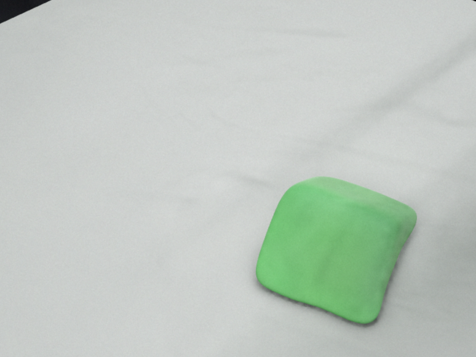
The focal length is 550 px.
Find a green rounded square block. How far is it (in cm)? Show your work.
Pixel: (318, 241)
Edge pixels: (271, 220), (392, 268)
Size in the image = √((392 − 271)² + (268 − 220)²) = 130 px
Actual size ≈ 7.9 cm
Depth = focal length × actual size ÷ size in the image = 550 × 7.9 ÷ 130 = 33.4 cm
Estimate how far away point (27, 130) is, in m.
0.49
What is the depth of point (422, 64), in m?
0.48
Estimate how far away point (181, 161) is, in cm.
44.2
